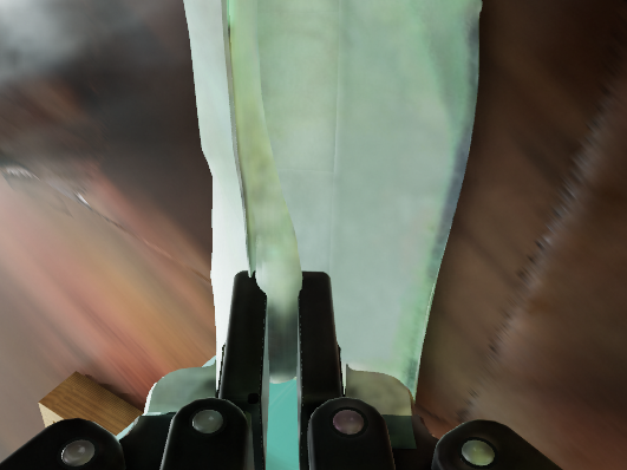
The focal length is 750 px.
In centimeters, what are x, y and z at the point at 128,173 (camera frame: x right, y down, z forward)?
(-6.7, -2.2, 27.0)

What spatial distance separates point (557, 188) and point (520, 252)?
0.072 feet

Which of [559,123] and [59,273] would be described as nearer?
[559,123]

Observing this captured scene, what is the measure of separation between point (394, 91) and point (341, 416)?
9.9 cm

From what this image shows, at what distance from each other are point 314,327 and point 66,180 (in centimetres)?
19.2

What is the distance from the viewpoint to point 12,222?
33.8 centimetres

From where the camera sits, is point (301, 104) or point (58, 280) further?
point (58, 280)

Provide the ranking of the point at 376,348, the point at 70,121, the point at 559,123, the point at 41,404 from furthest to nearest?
1. the point at 41,404
2. the point at 70,121
3. the point at 376,348
4. the point at 559,123

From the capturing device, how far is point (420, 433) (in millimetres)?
118

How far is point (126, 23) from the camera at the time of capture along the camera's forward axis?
231mm

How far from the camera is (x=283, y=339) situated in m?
0.142

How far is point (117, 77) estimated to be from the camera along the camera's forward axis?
0.807 ft

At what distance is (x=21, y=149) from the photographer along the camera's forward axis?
30.2cm

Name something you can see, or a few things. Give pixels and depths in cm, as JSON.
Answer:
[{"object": "wooden tray", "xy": [80, 383], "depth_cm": 37.5}]

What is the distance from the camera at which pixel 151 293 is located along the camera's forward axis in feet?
0.992

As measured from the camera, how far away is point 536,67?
16.7 centimetres

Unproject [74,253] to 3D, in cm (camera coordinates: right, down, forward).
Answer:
(-10.3, 0.8, 32.1)

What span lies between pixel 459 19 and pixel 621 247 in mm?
65
